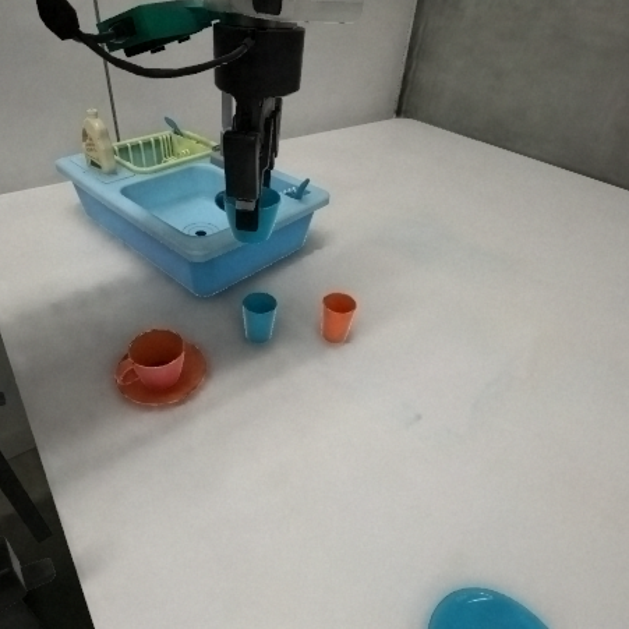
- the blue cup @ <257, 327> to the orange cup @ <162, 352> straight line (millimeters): 112
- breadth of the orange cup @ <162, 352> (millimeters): 60
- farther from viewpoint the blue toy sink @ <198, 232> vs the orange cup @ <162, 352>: blue toy sink
